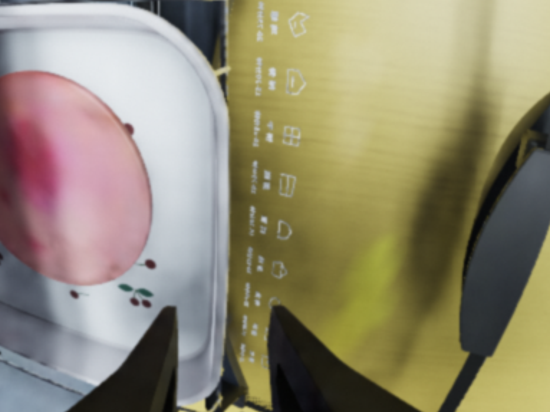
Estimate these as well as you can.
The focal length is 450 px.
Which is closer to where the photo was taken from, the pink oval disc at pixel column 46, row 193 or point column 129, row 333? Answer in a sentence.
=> Looking at the pink oval disc at pixel column 46, row 193 and point column 129, row 333, the camera sits closer to the pink oval disc at pixel column 46, row 193.
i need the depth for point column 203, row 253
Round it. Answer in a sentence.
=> Along the camera's viewing axis, point column 203, row 253 is 14 cm out.
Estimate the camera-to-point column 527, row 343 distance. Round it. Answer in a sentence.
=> Point column 527, row 343 lies at roughly 23 cm from the camera.
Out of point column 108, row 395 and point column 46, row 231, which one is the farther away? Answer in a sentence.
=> Checking point column 108, row 395 against point column 46, row 231, the farther from the camera turns out to be point column 46, row 231.
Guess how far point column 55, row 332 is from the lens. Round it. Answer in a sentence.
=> From where the picture was taken, point column 55, row 332 is about 18 cm away.
